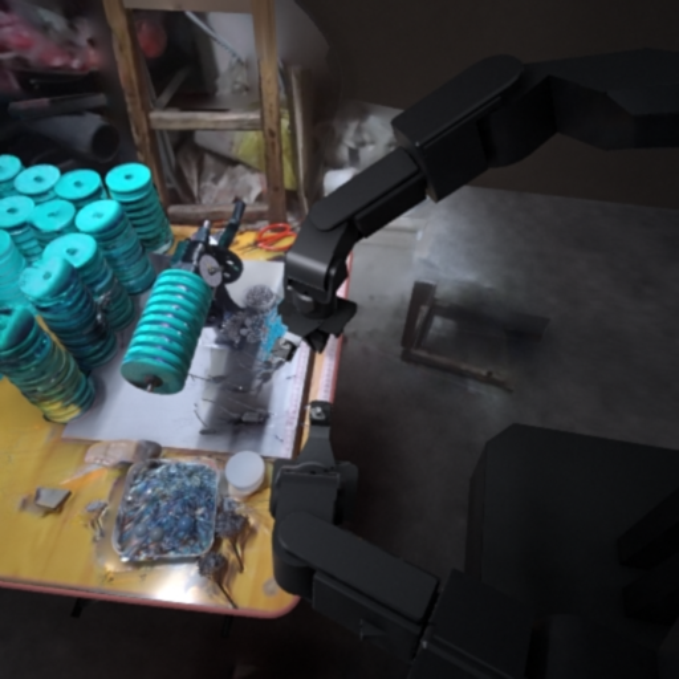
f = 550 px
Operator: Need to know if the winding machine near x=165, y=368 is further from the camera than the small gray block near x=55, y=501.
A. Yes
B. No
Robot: B
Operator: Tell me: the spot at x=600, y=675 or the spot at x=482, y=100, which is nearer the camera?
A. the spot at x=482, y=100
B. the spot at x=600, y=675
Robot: B
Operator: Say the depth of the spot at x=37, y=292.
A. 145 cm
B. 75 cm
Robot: B
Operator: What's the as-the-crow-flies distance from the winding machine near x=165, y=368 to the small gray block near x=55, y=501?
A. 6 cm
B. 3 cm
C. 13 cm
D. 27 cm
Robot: D
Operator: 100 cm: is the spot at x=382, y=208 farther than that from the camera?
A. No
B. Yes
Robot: A
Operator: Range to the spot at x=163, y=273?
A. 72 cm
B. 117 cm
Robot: A
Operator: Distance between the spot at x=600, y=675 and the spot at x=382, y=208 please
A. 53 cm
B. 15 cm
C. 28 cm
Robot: A
